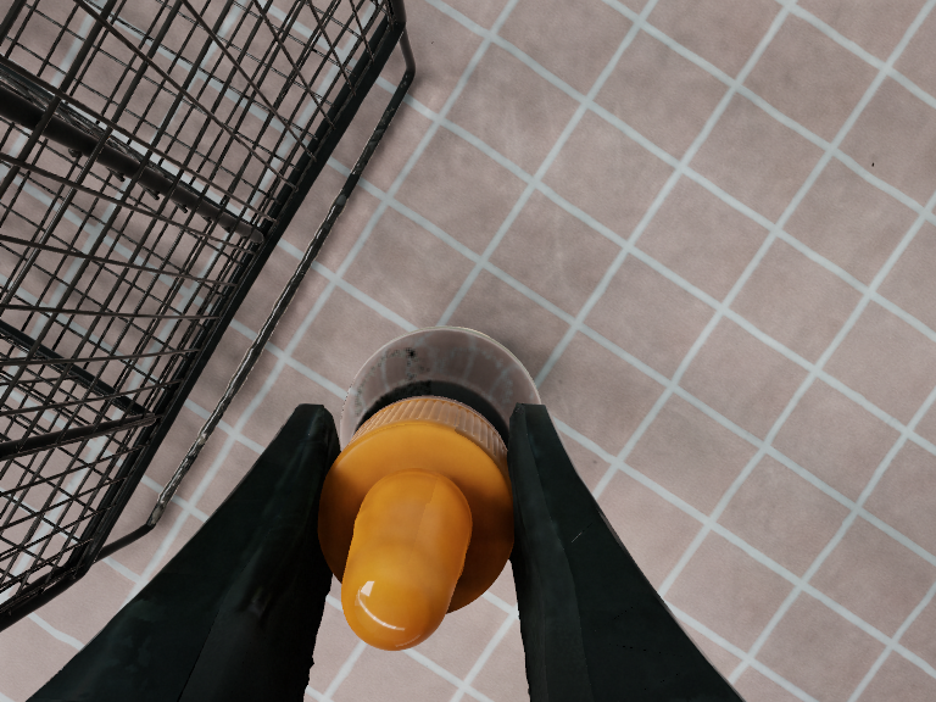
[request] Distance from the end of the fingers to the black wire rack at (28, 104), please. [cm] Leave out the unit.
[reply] 8.1
